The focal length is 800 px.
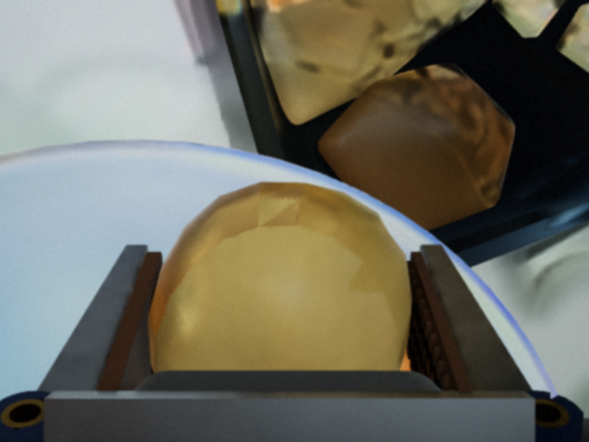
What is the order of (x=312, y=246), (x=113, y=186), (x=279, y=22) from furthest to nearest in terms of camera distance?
(x=279, y=22) > (x=113, y=186) > (x=312, y=246)

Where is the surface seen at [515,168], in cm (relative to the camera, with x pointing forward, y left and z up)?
(35.6, -9.8, 2.3)

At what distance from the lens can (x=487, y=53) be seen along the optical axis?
346 millimetres

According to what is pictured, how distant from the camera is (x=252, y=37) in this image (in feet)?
0.958

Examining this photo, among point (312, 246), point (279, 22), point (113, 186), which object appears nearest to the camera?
point (312, 246)

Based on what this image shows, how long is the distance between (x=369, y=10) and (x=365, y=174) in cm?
6.4

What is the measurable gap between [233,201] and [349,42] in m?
0.190

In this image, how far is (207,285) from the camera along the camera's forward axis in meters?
0.132

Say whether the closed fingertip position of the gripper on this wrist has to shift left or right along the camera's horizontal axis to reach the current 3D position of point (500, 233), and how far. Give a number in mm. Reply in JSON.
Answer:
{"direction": "right", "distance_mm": 85}

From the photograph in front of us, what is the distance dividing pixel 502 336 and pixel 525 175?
0.473 ft

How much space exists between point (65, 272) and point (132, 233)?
0.020 meters

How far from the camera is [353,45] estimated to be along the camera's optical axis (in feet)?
1.033

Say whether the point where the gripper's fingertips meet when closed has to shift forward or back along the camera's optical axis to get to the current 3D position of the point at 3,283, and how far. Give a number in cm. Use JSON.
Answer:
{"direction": "forward", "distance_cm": 3.1}

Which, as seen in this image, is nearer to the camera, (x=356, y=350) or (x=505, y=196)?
(x=356, y=350)

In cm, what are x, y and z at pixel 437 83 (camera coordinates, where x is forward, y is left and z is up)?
(32.4, -5.8, 5.6)

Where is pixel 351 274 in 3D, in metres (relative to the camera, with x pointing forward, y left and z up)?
(0.134, -0.010, -0.009)

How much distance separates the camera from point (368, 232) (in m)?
0.142

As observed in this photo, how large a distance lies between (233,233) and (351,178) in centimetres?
19.3

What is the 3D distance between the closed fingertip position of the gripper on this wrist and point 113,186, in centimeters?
5.6

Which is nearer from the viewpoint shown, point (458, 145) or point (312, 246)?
point (312, 246)

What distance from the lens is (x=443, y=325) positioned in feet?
0.442

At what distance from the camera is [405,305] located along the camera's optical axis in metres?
0.146

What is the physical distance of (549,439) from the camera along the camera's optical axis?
0.099 meters

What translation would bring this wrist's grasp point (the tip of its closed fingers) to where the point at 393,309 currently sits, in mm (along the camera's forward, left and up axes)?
(-26, -20, -2)

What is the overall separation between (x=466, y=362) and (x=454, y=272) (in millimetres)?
31

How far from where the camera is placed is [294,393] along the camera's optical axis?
4.5 cm

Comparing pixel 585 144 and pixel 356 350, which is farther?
pixel 585 144
